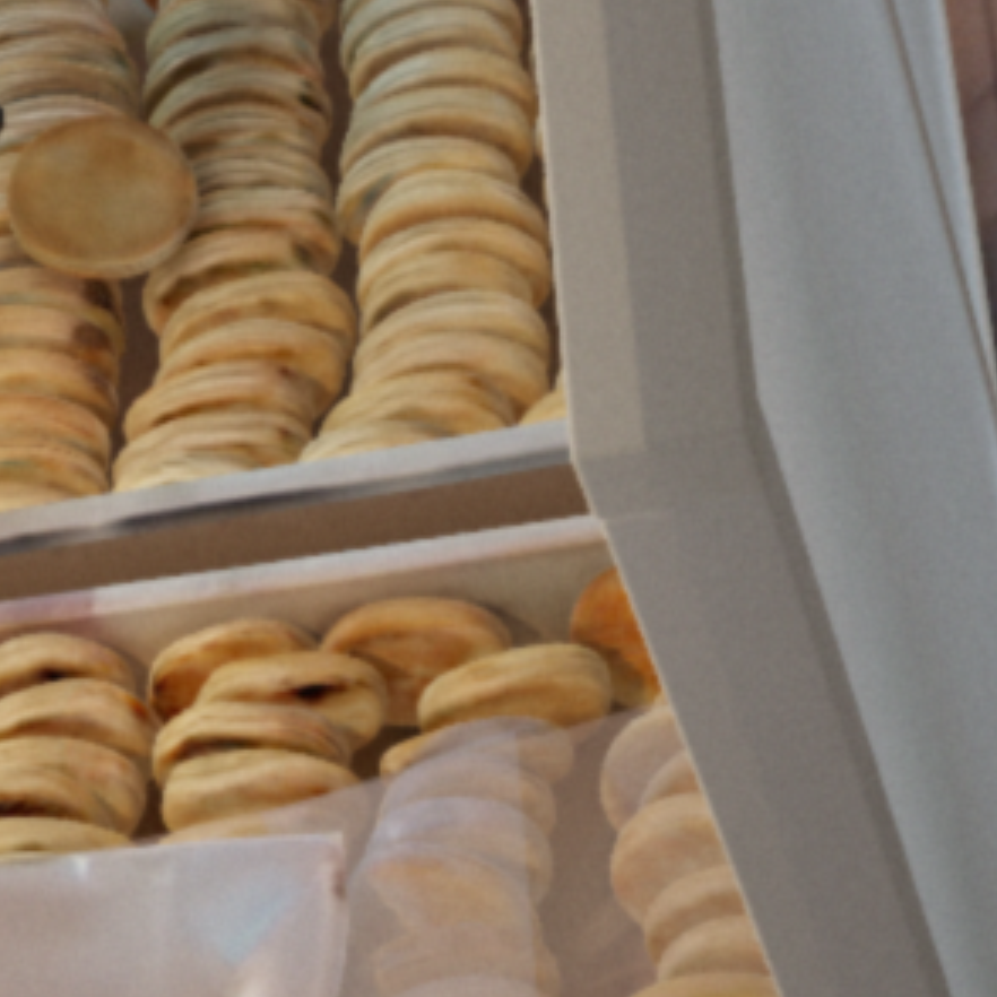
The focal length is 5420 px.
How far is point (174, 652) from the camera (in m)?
2.631
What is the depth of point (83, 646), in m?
2.639
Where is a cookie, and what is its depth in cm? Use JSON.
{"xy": [490, 412], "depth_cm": 268.7}
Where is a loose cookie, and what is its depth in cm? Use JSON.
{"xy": [79, 211], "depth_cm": 277.1}
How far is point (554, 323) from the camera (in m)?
2.789
